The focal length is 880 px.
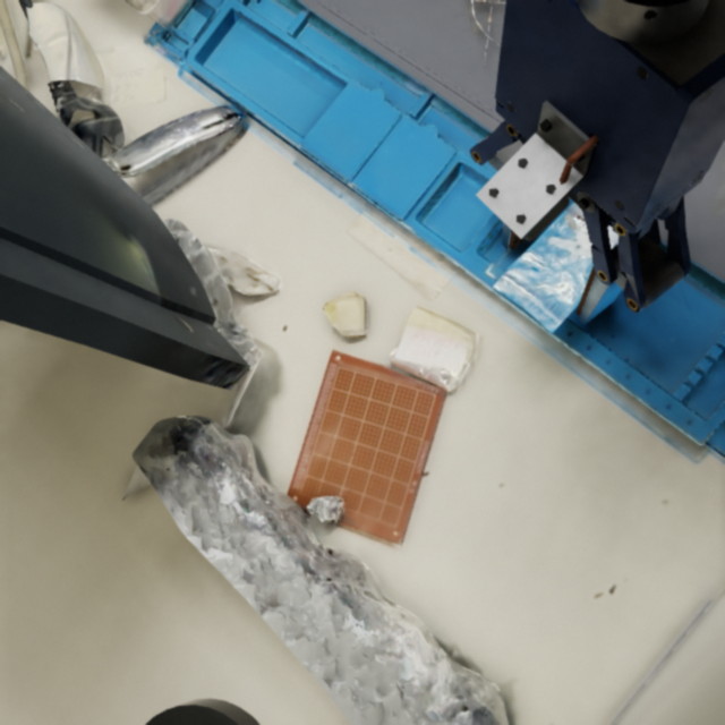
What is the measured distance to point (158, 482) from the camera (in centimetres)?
45.0

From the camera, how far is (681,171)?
32.1 cm

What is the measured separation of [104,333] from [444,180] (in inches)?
8.56

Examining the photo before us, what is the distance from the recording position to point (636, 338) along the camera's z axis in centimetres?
44.9

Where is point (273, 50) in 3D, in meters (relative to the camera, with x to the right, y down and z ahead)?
(-0.055, -0.194, 0.548)

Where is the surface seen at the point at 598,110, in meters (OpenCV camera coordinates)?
(0.083, -0.089, 0.311)

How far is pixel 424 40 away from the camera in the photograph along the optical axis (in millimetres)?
507

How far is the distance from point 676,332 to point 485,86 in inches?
6.74

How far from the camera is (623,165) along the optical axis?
0.32 meters

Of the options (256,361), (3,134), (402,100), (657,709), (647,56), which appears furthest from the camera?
(402,100)

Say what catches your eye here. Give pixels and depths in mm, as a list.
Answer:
- brown perfboard (348, 453): 488 mm
- small white packet (432, 337): 481 mm

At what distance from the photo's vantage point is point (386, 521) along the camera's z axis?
0.47 m

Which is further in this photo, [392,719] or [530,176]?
[392,719]

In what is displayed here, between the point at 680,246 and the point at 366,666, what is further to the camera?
the point at 366,666

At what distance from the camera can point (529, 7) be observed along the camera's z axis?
30.7 cm

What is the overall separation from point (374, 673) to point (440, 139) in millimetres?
283

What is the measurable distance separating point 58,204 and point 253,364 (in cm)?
14.0

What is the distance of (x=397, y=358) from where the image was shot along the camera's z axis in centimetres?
48.5
